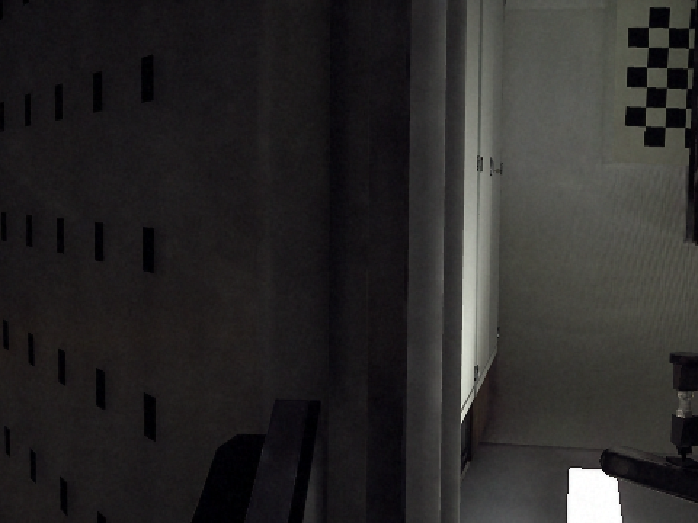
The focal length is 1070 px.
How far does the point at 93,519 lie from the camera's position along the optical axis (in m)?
0.284

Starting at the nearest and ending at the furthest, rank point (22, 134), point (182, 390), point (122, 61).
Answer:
point (182, 390), point (122, 61), point (22, 134)

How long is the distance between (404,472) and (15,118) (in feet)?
0.842

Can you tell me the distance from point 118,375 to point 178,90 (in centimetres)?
7.9

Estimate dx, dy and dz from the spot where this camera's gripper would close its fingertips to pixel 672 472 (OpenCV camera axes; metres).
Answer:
(0.292, 0.191, 0.930)

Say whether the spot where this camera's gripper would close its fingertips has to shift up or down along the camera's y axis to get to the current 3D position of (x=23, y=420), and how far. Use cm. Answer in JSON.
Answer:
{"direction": "down", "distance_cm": 2.8}

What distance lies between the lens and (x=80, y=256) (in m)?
0.288

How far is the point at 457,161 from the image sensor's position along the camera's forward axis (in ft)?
0.530

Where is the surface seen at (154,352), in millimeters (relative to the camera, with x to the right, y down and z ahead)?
(-43, 20, 238)

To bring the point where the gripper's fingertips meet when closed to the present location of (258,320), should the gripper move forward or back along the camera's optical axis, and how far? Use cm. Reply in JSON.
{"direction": "forward", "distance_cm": 2.7}

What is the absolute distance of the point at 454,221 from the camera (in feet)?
0.531

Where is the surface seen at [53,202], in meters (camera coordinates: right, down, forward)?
(-0.087, -0.017, 0.312)

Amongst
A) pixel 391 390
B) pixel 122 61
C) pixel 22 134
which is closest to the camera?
pixel 391 390

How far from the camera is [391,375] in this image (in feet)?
0.486

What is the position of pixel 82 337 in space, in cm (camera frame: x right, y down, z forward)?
(-7.3, 2.1, 28.9)

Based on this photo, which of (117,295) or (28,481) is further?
(28,481)

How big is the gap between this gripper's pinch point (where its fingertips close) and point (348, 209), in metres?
0.060

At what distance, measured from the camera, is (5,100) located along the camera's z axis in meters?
0.364

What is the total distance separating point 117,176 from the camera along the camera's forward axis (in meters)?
0.258

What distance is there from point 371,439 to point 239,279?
5.4cm

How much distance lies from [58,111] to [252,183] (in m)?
0.132

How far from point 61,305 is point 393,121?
0.611ft

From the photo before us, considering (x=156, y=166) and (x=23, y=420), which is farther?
(x=23, y=420)

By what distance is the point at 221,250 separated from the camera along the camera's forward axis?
20.3cm

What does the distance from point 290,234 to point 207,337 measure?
1.31 inches

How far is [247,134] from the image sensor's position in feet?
0.627
